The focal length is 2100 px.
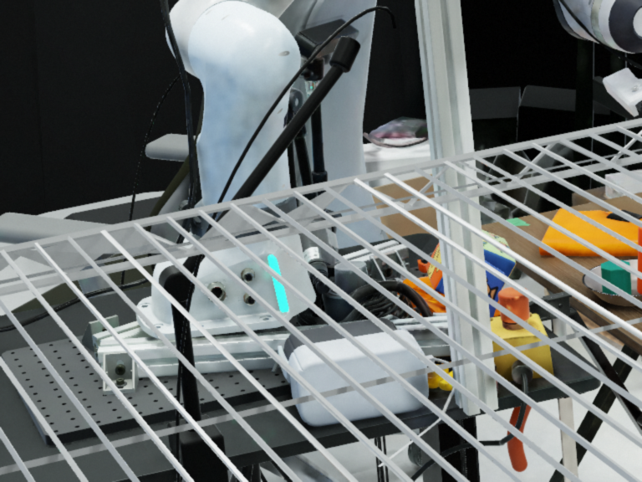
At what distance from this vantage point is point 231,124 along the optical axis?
2.494 meters

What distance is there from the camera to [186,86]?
253.3 centimetres

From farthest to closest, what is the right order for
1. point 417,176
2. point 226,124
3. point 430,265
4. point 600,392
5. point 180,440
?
point 417,176, point 600,392, point 430,265, point 226,124, point 180,440

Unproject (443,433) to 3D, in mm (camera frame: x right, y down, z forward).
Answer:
(159, 250, 2733)

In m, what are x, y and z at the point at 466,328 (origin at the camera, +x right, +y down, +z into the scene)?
(0.165, 0.099, 2.384)

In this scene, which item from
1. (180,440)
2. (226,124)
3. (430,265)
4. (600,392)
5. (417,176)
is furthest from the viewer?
(417,176)

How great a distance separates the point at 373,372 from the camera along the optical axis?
2411mm

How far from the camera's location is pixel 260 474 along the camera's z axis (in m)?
3.106

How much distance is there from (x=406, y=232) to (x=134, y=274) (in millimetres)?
818

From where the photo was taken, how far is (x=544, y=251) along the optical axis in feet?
9.500

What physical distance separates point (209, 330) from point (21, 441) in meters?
0.265

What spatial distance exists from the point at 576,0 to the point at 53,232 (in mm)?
947

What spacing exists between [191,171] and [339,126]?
74.9cm

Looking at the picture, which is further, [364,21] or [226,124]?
[364,21]

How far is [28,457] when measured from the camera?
2422 mm

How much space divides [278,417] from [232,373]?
0.429 feet

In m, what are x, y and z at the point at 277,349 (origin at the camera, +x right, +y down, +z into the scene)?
(-0.051, 0.129, 2.509)

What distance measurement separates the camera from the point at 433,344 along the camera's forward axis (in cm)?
255.8

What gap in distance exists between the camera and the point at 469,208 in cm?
234.1

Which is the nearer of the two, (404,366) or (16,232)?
(404,366)

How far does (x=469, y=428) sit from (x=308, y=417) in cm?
39.1

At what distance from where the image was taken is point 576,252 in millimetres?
2882

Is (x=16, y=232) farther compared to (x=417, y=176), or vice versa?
(x=417, y=176)
